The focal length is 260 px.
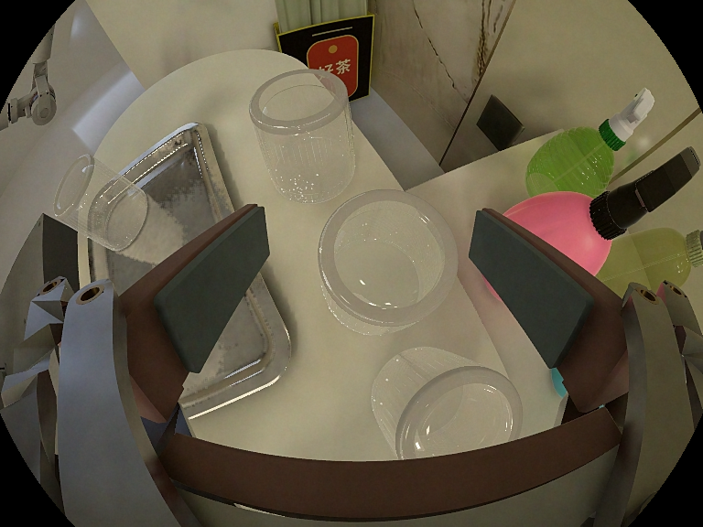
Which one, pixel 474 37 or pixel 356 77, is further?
pixel 356 77

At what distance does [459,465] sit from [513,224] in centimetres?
7.6

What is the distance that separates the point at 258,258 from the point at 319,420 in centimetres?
16.1

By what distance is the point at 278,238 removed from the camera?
222 mm

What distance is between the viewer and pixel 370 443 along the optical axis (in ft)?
0.586

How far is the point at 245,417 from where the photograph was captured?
0.183 metres

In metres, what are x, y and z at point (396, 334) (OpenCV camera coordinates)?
(0.036, 0.056, 0.202)

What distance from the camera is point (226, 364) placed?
0.636ft

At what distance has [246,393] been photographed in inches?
6.85

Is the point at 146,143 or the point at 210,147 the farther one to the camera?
the point at 146,143

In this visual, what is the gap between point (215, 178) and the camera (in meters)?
0.221

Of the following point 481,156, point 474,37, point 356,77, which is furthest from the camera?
point 356,77

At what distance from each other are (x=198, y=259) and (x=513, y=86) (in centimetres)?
53.1

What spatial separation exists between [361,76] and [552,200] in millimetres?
771

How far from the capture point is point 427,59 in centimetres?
48.2

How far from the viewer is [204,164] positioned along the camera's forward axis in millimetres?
228

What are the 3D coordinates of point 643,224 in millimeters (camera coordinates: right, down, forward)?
(435, -58, 214)
